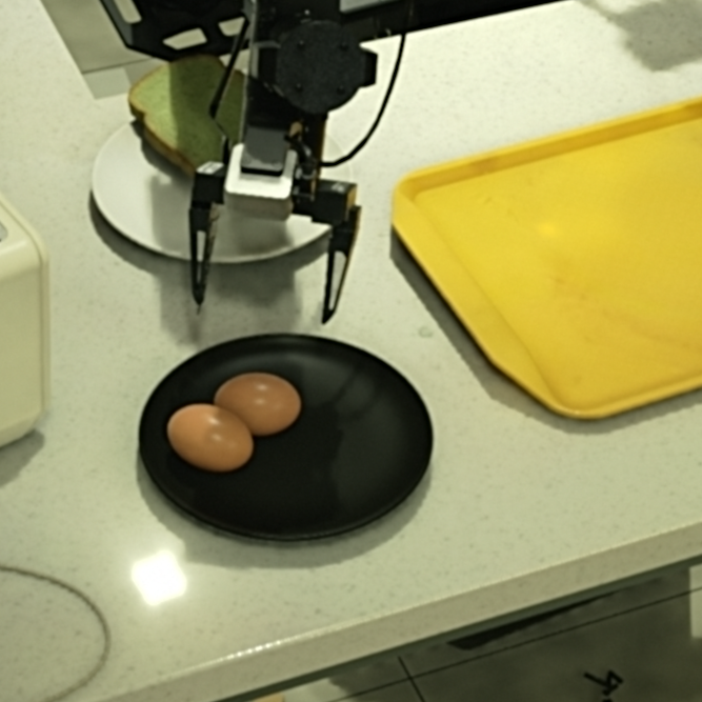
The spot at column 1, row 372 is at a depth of 1.5 metres.
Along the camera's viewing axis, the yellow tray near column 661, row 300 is 1.7 metres out.
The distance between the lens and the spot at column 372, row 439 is 1.6 metres.
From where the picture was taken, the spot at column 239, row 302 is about 1.7 metres away.
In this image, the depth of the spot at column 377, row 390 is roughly 1.6 metres.
